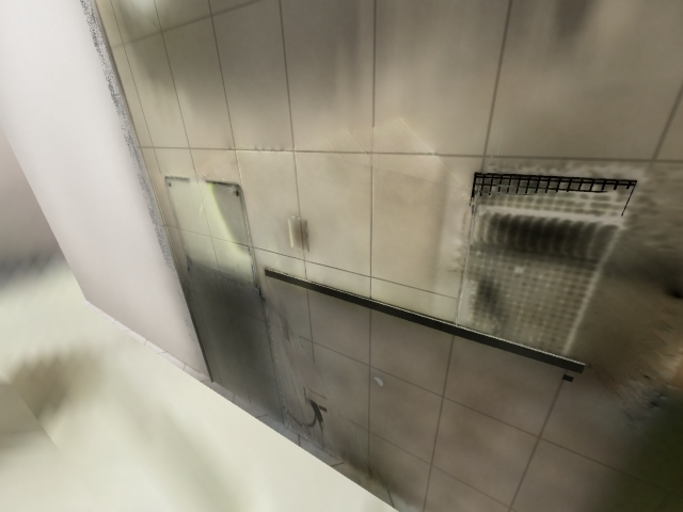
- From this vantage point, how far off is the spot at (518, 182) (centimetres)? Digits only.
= 59.2
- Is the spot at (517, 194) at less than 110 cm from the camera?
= Yes.
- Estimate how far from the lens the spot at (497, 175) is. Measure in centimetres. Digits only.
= 60.1
